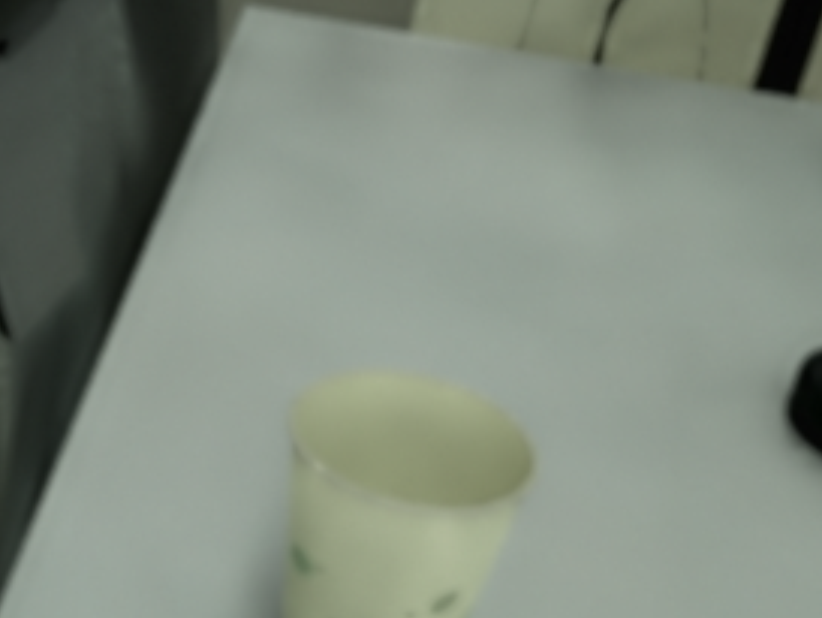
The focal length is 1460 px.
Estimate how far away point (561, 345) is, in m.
0.66
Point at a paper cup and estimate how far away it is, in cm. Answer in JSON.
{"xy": [401, 498], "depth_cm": 47.2}
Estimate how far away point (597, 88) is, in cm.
99.2
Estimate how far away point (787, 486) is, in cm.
58.4
